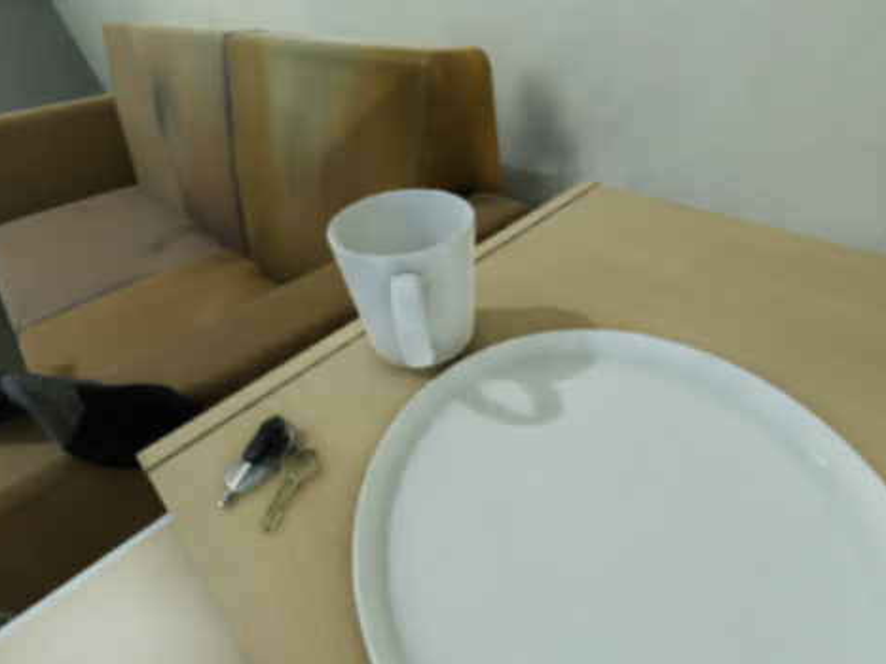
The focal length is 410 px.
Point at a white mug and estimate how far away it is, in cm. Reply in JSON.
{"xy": [397, 274], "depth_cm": 23.4}
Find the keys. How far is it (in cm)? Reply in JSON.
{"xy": [262, 452], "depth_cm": 25.4}
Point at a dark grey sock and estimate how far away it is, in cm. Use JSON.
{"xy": [112, 431], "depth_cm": 31.4}
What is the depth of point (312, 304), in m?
0.445
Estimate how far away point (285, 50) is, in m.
0.672
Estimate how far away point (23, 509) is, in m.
0.309
